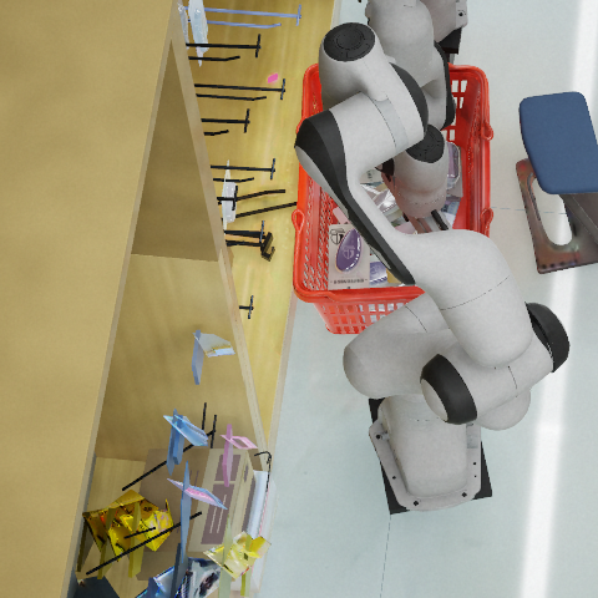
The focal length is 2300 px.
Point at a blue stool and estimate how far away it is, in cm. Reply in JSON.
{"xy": [557, 143], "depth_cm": 394.9}
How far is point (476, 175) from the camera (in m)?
3.966
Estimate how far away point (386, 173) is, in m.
3.863
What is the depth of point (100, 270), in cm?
246.4
